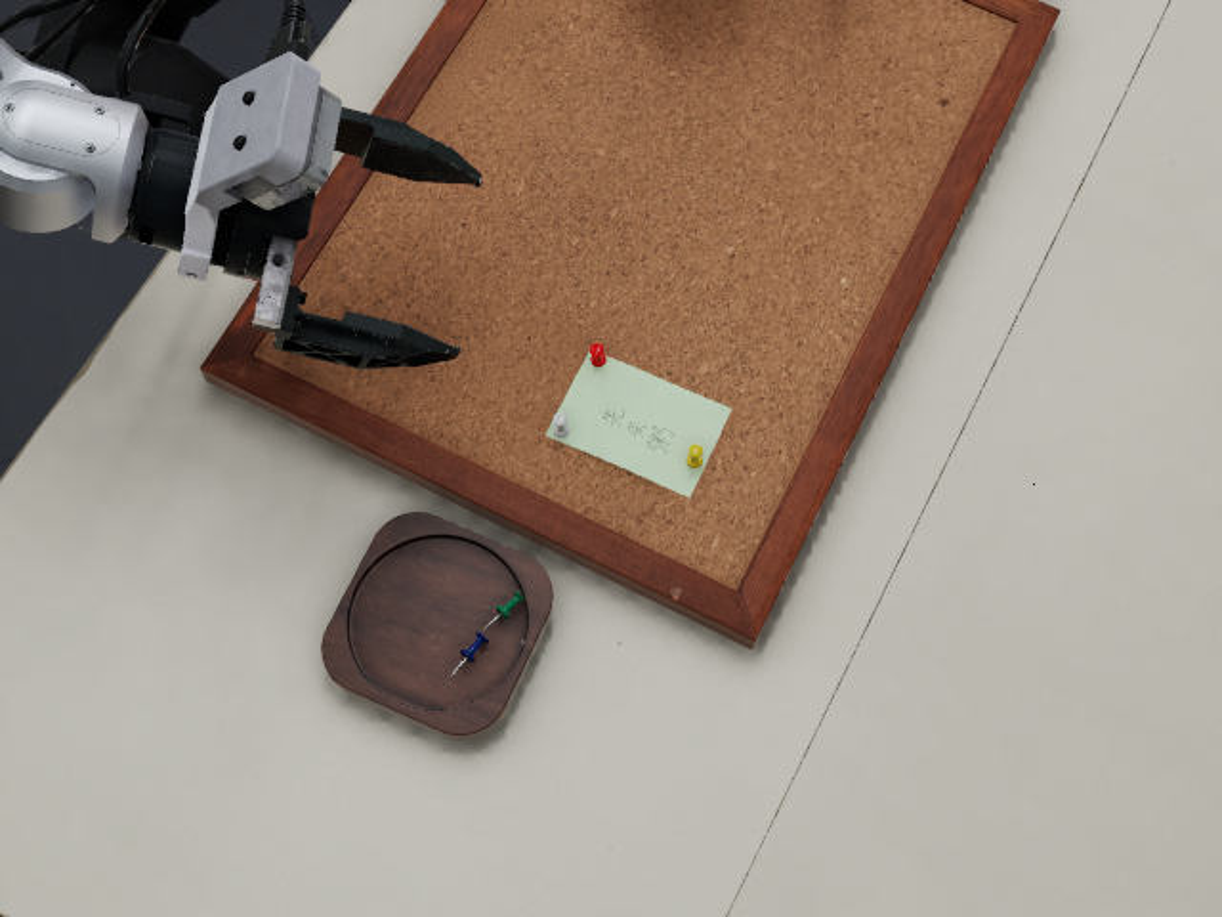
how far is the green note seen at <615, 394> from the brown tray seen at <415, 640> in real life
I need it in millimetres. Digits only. 154
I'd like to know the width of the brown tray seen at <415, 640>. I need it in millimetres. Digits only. 91
